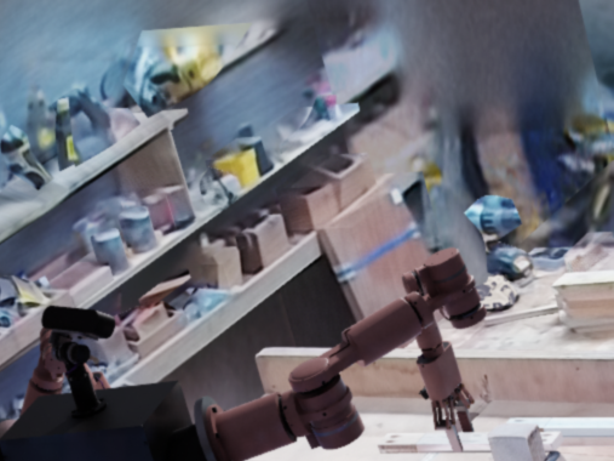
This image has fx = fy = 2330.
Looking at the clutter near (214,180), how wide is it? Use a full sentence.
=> The width across the clutter near (214,180) works out to 0.3 ft.
